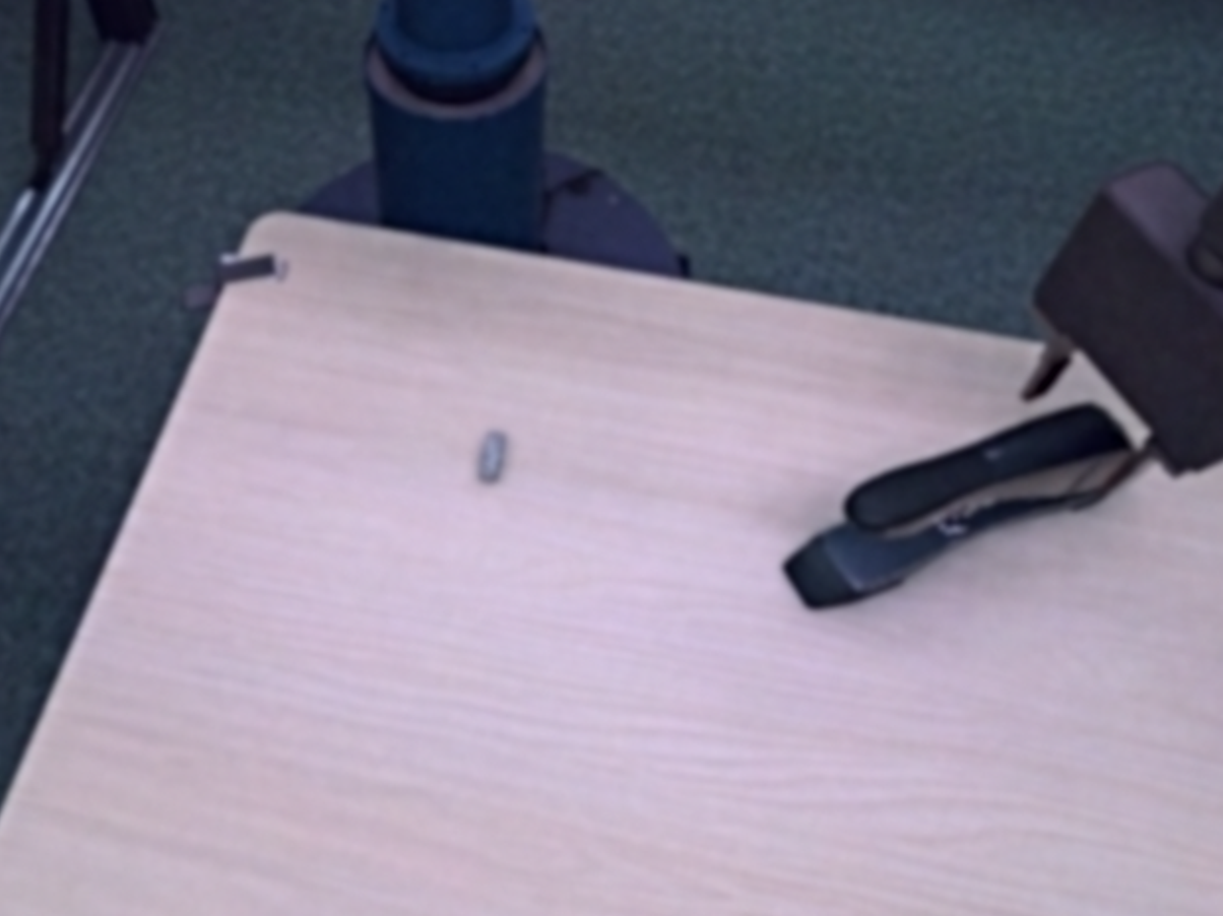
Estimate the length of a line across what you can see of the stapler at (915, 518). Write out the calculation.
Actual span ~ 22.5 cm
Opposite edges: (783, 574), (1130, 429)
Span in the image = sqrt((1130 - 783)**2 + (574 - 429)**2) = 376 px
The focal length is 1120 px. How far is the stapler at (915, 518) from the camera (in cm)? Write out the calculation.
Distance from the camera = focal length * actual span / span in the image = 1120 * 22.5 / 376 = 67.0 cm
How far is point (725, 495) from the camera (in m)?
0.74
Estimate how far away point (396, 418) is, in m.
0.77
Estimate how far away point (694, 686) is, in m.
0.68
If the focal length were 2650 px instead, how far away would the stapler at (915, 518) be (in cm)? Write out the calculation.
Distance from the camera = focal length * actual span / span in the image = 2650 * 22.5 / 376 = 158.6 cm
